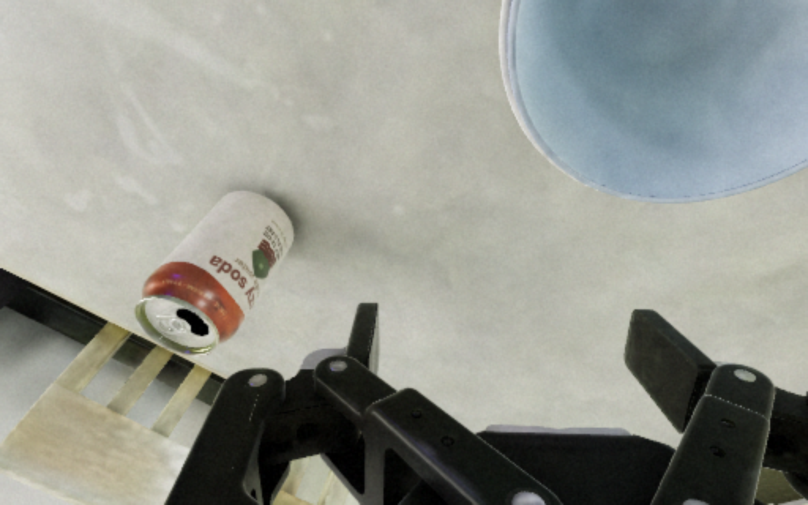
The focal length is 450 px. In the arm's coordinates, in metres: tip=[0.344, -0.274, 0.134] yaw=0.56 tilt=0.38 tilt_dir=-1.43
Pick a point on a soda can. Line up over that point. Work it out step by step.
Soda can: pixel (207, 316)
Going straight down, the gripper lands at: (504, 132)
Gap right in the image ≈ -0.166 m
Gap up in the image ≈ -0.080 m
Image right, in the arm's axes = (cos(yaw), sin(yaw)) = (cos(0.56), sin(0.56)) = (0.847, 0.531)
Image up, in the arm's axes = (-sin(yaw), cos(yaw)) = (-0.531, 0.847)
Move = gap right * image right + gap up * image up = -0.166 * (0.847, 0.531) + (-0.080) * (-0.531, 0.847) = (-0.098, -0.156) m
New position = tip + move = (0.344, -0.274) + (-0.098, -0.156) = (0.246, -0.430) m
Distance to move = sqrt((-0.098)^2 + (-0.156)^2) = 0.184 m
Lined up before the move (within 0.02 m)? 0.184 >= 0.02, so no
